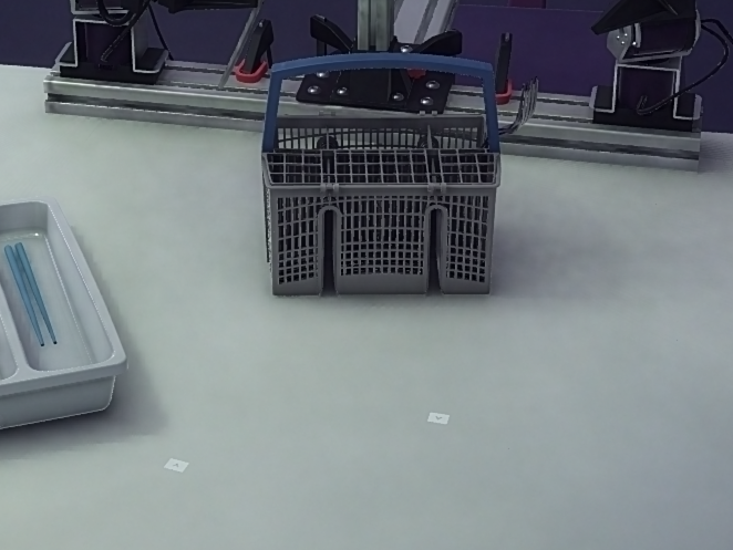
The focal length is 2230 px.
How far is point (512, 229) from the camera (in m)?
2.23
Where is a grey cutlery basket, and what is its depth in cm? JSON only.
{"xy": [455, 184], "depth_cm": 206.3}
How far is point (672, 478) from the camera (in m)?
1.86
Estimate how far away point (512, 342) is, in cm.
204.6
